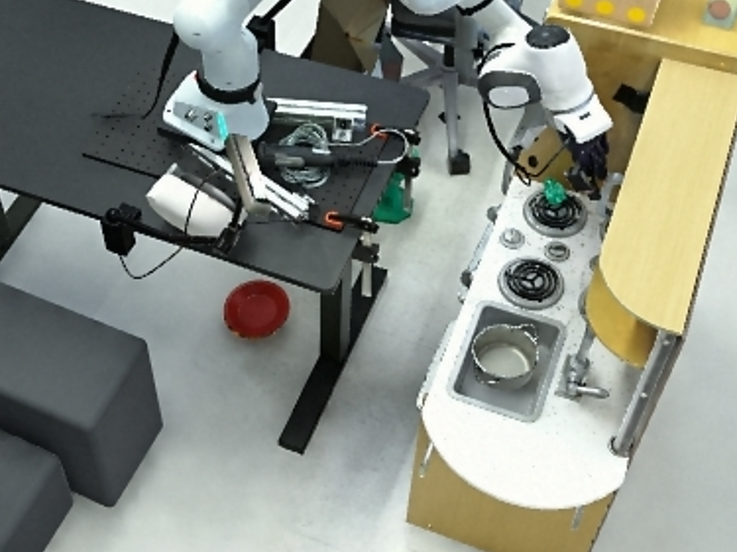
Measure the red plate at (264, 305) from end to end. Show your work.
Actual span ≈ 16.9 cm
Opposite edges: (235, 329), (278, 286)
Span in pixels = √((278 - 235)² + (329 - 286)²) = 61 px
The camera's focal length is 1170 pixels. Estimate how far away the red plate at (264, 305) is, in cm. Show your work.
Distance = focal length × actual span / span in pixels = 1170 × 16.9 / 61 = 324.1 cm
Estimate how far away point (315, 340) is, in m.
3.05
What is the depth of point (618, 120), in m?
2.37
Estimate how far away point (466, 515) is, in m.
2.57
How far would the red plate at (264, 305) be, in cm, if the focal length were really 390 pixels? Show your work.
Distance = focal length × actual span / span in pixels = 390 × 16.9 / 61 = 108.0 cm
